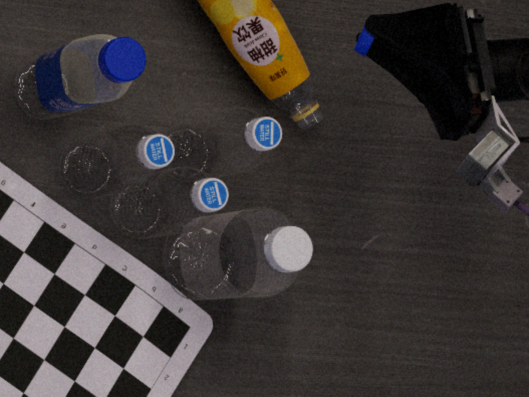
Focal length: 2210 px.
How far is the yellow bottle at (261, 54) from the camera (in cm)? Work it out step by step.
True size ≈ 5.8 cm
Opposite edges: (242, 67), (291, 35)
Size in the image = √((291 - 242)² + (67 - 35)²) = 59 px
Distance from the camera = focal length × true size / size in the image = 2210 × 5.8 / 59 = 217.3 cm
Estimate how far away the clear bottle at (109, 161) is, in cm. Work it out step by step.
True size ≈ 6.1 cm
Opposite edges: (103, 130), (117, 194)
Size in the image = √((117 - 103)² + (194 - 130)²) = 66 px
Distance from the camera = focal length × true size / size in the image = 2210 × 6.1 / 66 = 204.3 cm
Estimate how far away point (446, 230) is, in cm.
230.0
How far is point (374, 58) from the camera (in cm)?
202.6
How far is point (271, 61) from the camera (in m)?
2.176
